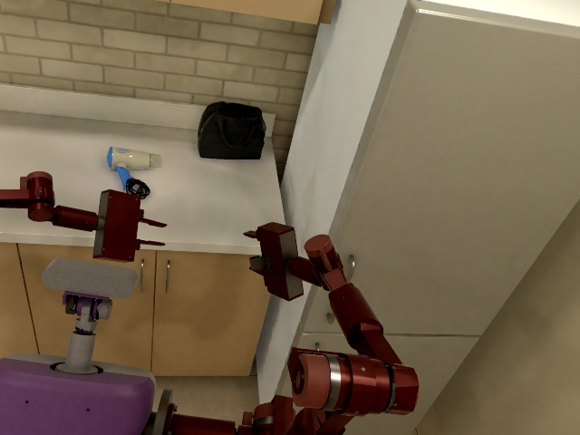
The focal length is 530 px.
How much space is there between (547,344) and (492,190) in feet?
2.32

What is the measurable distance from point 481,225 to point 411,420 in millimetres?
1072

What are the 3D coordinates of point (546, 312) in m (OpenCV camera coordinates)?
(0.843, 0.311, 1.738)

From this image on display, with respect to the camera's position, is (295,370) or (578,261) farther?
(578,261)

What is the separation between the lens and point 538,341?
1767 millimetres

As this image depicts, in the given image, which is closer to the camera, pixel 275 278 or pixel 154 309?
pixel 275 278

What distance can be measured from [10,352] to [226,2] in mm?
1455

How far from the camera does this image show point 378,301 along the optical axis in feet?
5.17

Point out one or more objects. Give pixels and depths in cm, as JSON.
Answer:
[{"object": "black bag", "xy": [243, 140], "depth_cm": 193.9}, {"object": "black coiled cord", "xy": [130, 189], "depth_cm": 169.7}]

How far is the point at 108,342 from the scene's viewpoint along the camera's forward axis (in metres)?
1.95

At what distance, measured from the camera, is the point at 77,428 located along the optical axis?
0.87 m

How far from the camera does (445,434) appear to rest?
7.547 feet

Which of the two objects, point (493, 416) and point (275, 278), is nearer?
point (275, 278)

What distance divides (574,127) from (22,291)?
1.66 metres

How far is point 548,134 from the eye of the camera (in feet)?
4.03

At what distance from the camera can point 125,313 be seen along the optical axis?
1.85 meters

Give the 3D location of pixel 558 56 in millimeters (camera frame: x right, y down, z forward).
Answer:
(555, -332, 1095)

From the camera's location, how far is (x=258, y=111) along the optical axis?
1895mm
